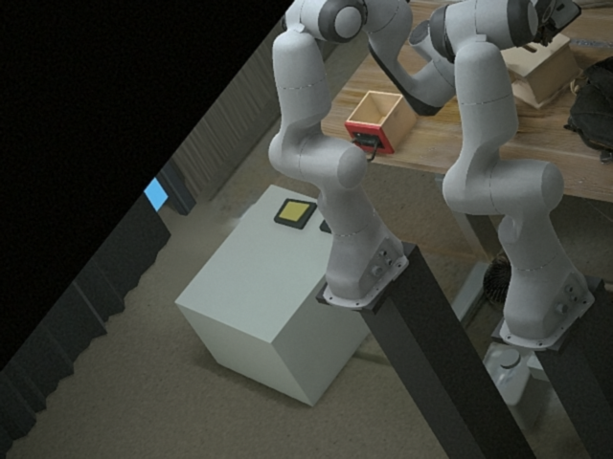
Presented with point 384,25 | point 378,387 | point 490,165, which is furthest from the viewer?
point 378,387

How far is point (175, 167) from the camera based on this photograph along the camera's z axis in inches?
233.79

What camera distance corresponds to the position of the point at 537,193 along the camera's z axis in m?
3.453

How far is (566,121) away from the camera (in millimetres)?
4147

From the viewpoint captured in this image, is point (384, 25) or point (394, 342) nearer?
point (384, 25)

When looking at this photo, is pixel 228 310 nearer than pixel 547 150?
No

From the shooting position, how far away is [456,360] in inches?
167.38

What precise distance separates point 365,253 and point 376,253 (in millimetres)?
29

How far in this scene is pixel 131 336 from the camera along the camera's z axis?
224.45 inches

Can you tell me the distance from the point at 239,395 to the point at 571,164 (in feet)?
5.325

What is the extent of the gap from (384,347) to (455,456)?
17.22 inches

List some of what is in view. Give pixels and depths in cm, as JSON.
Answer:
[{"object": "wooden drawer", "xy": [387, 123], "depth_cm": 430.8}]

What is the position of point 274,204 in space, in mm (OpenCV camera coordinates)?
(-98, -77, 5368)

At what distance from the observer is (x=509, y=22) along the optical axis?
11.319ft

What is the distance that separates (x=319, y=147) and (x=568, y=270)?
0.598 m

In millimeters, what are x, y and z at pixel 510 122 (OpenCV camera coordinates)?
(400, -210, 3461)

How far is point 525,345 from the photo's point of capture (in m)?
3.672

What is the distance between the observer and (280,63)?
3732mm
